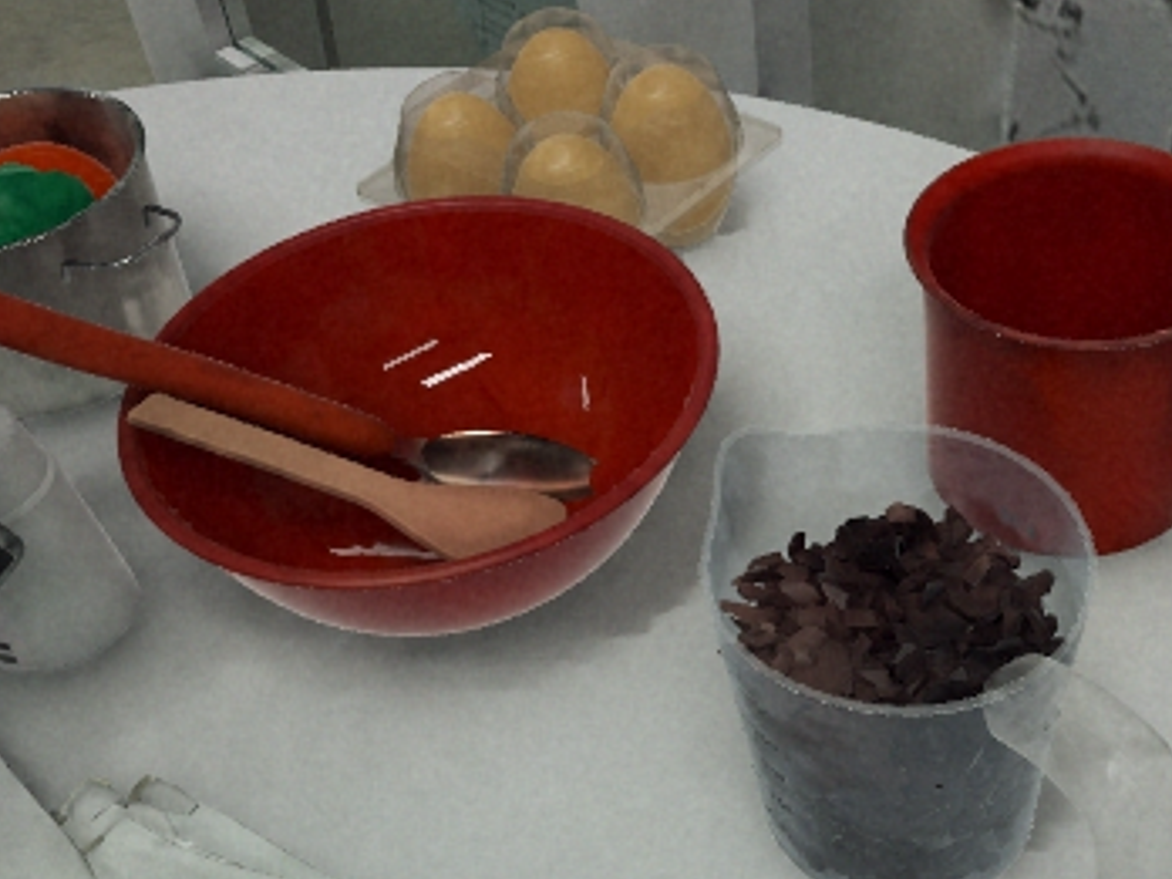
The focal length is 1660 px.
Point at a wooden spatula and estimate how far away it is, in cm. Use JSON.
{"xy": [506, 516], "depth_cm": 46.3}
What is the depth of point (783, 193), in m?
0.588
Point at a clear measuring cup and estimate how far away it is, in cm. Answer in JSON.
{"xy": [850, 796], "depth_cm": 34.3}
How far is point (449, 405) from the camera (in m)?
0.510
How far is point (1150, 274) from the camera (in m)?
0.467
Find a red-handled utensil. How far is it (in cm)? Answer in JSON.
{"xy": [79, 348], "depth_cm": 43.6}
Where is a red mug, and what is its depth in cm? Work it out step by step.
Position in the image: (1086, 308)
Edge pixels: (1034, 141), (1165, 534)
Size in the image = √((1165 − 1034)² + (534 − 141)²) = 414 px
True size ≈ 11.3 cm
Depth = focal length × true size / size in the image = 1660 × 11.3 / 414 = 45.3 cm
